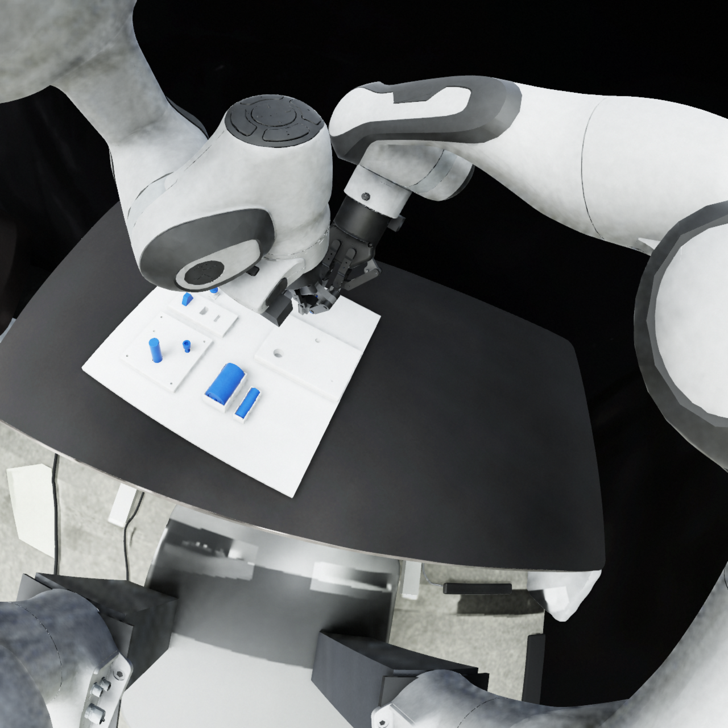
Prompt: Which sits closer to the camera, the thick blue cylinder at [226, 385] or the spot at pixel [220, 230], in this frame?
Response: The spot at pixel [220, 230]

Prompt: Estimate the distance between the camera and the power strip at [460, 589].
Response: ~47.6 inches

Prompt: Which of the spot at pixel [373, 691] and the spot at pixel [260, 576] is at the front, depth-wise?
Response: The spot at pixel [373, 691]

